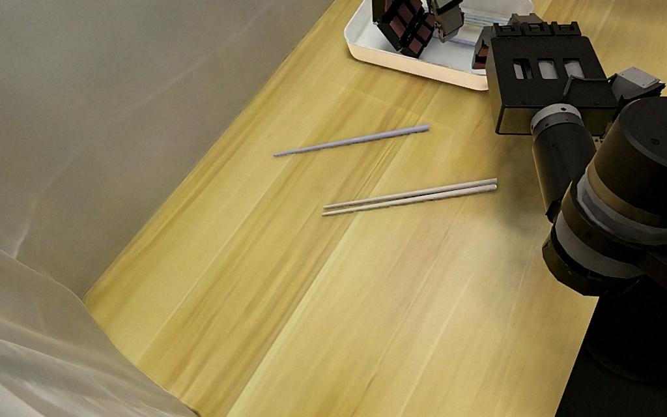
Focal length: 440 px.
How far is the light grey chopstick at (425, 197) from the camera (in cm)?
62.1
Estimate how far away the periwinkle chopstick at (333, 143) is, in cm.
68.5
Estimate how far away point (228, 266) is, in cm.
62.4
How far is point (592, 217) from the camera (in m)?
0.285
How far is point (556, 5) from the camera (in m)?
0.773
